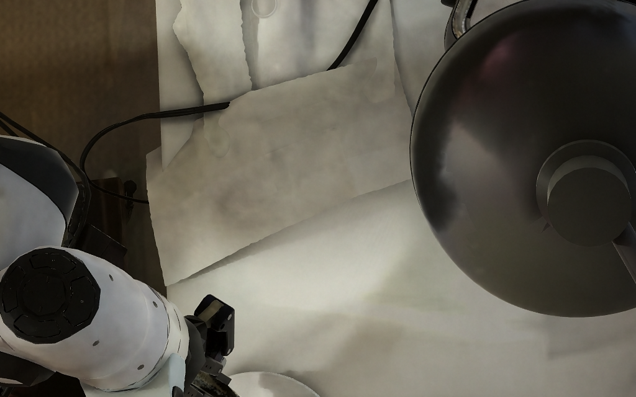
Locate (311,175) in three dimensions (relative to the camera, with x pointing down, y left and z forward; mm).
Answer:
(-21, 6, 1628)

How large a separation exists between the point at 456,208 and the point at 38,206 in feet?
1.366

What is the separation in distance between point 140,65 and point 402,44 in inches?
38.02

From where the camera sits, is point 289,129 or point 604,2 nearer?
point 604,2

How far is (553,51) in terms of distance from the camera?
0.993 meters

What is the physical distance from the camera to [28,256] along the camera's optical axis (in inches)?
49.35

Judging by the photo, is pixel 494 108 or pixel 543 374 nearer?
pixel 494 108

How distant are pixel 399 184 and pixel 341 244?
0.254 ft

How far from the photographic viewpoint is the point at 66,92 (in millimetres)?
2607

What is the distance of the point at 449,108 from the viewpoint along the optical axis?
1.017 metres

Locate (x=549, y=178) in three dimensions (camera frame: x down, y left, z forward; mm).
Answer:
(-10, -122, 946)

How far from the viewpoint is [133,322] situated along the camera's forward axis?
4.221 feet

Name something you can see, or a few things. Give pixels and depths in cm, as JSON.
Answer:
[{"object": "black power cord", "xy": [143, 116], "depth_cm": 172.8}, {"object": "white paper sheet", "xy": [293, 141], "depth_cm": 164.9}]

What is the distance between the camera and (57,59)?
2.625 meters

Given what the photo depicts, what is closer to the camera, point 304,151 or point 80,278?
point 80,278

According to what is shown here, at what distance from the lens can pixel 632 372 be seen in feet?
5.098

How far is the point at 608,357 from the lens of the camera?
1.563 metres

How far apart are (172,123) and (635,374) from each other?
1.648ft
